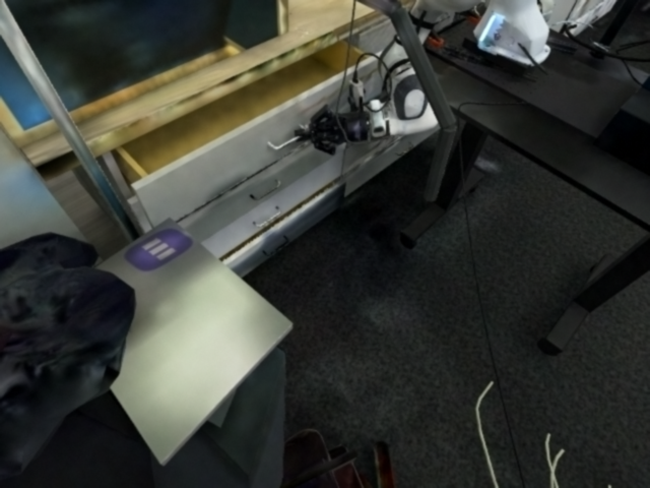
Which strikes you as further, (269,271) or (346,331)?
(269,271)

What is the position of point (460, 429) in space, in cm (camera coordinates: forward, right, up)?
(134.5, 45.0, -61.5)

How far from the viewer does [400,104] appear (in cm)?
91.7

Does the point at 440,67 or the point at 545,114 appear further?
the point at 440,67

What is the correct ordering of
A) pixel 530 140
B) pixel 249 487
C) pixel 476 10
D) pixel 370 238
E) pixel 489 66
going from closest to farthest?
pixel 249 487 < pixel 530 140 < pixel 489 66 < pixel 476 10 < pixel 370 238

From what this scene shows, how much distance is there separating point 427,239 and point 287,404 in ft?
2.95

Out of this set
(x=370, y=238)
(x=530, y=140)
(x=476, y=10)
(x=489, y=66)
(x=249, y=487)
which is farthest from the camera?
(x=370, y=238)

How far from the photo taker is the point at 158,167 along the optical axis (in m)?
0.98

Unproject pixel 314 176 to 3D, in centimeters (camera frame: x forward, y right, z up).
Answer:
(147.8, -3.9, 24.6)

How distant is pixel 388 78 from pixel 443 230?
1005 millimetres

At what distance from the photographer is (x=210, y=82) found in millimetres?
907

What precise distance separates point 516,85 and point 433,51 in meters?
0.27

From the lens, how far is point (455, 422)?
135.7 centimetres

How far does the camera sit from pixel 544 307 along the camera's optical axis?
1.61 meters

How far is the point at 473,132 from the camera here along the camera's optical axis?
4.609 feet

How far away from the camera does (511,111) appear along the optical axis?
1.10m

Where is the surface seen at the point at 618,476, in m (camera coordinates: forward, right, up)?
(1.289, 0.932, -0.738)

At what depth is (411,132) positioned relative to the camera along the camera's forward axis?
1001mm

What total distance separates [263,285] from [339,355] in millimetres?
408

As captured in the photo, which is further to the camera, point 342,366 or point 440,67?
point 342,366

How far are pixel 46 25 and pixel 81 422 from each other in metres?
0.65

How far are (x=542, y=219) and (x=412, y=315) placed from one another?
82.8 centimetres

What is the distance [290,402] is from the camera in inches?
53.90
